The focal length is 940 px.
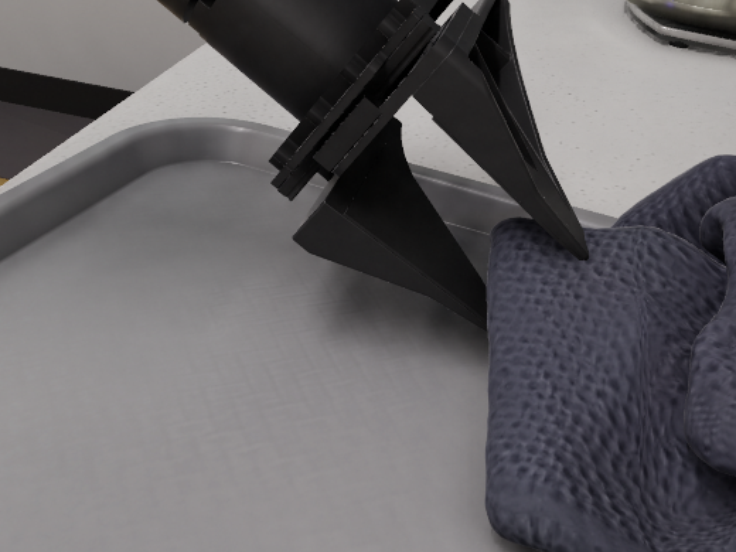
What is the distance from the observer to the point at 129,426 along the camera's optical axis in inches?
11.82

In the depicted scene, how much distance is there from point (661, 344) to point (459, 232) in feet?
0.514

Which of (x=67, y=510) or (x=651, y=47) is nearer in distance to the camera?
(x=67, y=510)

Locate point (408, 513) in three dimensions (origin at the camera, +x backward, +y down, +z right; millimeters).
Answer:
(-281, 71, 12)

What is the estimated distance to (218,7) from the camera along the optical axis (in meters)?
0.323

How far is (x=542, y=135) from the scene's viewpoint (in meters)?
0.561

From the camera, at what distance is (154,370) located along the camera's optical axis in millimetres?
327

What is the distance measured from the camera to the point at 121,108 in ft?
1.755

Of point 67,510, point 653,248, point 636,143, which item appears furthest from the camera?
point 636,143

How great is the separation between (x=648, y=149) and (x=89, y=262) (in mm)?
337

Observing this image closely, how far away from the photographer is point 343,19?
0.322 m

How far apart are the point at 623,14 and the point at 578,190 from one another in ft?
1.252

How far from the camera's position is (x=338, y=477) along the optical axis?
290 mm

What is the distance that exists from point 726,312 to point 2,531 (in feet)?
0.734

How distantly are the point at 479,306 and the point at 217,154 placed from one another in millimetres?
197

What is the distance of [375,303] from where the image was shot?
37.8cm

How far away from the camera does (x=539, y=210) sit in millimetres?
308

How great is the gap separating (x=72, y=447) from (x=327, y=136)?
131 mm

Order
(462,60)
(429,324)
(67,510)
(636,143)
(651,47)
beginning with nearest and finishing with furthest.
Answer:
(67,510) → (462,60) → (429,324) → (636,143) → (651,47)

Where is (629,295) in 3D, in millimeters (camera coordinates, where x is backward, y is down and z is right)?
(-304, 6, 83)

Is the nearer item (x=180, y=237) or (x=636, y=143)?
(x=180, y=237)

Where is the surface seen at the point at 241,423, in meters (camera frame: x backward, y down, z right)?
(-0.307, 0.049, -0.042)

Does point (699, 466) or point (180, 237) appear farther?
point (180, 237)
